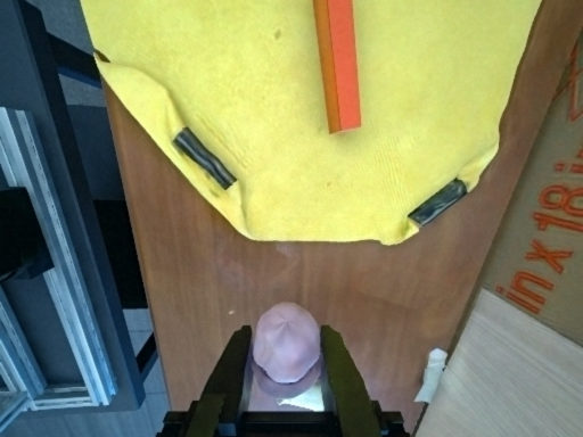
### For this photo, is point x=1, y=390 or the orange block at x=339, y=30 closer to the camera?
The orange block at x=339, y=30

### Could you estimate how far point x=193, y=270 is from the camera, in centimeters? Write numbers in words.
Eighteen centimetres

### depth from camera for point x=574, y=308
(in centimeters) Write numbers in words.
Fifteen centimetres

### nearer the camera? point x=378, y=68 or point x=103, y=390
Point x=378, y=68

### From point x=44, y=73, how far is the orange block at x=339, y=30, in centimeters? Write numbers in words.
Twenty-seven centimetres

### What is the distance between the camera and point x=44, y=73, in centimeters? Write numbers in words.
Eighteen centimetres

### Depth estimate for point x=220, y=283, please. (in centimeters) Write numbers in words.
Nineteen centimetres

